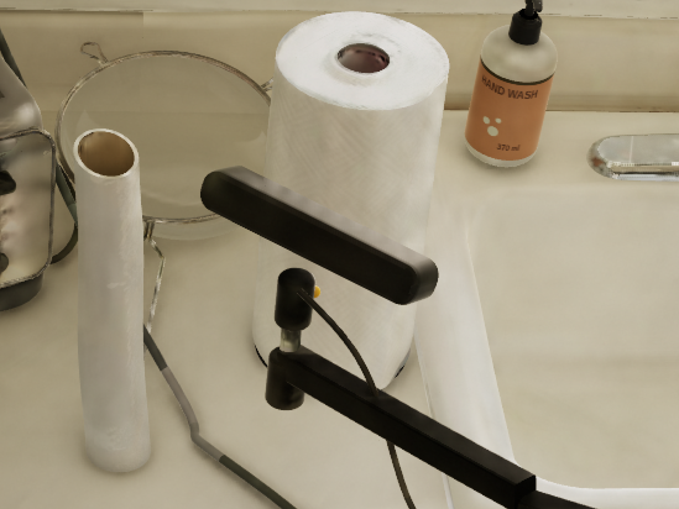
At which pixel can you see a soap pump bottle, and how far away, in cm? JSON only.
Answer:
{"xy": [520, 113], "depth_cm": 255.7}

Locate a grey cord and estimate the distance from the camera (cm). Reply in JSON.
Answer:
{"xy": [158, 355], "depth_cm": 231.1}

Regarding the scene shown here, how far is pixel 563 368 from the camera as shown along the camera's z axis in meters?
2.686

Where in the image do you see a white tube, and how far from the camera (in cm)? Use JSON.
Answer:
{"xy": [120, 425], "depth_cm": 222.4}

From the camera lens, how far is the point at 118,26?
102.33 inches

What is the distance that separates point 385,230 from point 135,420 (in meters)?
0.240

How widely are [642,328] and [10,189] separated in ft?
2.223

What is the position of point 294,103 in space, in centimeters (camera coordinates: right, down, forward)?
(-3.3, -11.4, 219.5)

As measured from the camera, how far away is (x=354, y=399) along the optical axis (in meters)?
1.956

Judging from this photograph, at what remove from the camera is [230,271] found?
2.464 metres

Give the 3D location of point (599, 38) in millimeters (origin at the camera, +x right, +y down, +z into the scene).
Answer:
(236, -196, 2664)

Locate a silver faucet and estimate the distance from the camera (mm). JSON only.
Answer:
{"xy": [630, 151], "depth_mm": 2621}

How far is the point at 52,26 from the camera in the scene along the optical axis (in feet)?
8.502

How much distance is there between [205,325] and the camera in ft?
7.888

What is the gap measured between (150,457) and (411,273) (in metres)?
0.423

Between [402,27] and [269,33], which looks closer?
[402,27]

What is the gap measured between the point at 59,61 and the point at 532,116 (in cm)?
42.4

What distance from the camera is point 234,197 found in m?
1.978

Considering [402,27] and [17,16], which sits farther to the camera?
[17,16]

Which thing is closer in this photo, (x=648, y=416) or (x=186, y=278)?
(x=186, y=278)

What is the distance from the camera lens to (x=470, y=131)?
2.594m
